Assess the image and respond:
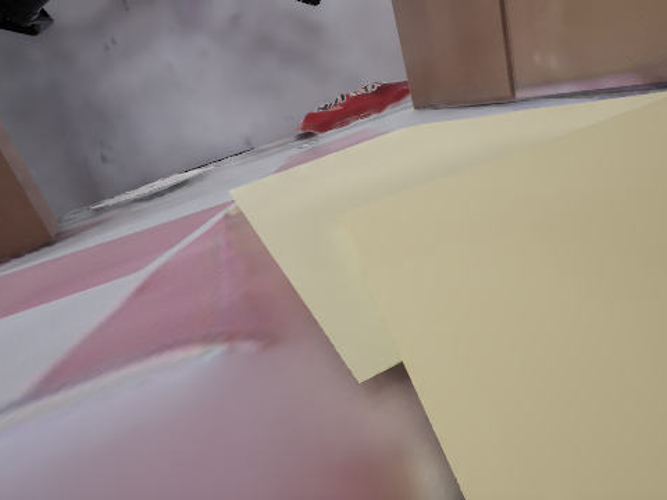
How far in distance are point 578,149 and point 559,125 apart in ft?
0.125

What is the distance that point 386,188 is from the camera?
9.8 cm

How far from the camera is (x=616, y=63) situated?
0.142 meters

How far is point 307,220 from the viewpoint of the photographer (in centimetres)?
9.3

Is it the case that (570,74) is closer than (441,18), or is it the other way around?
(570,74)

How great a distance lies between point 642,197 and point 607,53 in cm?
13.8

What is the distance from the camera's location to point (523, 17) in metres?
0.188

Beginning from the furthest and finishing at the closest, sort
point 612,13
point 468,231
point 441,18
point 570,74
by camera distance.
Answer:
1. point 441,18
2. point 570,74
3. point 612,13
4. point 468,231

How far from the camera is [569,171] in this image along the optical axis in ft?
0.202

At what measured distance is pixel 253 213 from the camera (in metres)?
0.122

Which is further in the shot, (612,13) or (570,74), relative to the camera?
(570,74)

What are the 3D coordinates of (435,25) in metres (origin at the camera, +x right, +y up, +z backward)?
(0.078, 0.172, -0.297)

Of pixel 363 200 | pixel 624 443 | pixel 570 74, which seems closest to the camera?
pixel 624 443

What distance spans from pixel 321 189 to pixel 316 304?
0.262 ft

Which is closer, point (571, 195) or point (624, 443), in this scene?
point (624, 443)

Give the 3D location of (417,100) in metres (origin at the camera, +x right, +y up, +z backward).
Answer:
(0.085, 0.152, -0.394)

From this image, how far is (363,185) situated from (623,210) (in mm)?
72

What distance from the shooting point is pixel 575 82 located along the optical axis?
0.166 meters

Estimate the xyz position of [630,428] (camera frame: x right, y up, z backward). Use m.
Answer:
(0.017, -0.010, -0.022)

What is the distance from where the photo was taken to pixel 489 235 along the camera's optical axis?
4.8 centimetres

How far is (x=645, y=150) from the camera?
6.0 centimetres

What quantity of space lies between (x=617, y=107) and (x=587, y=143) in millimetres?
43
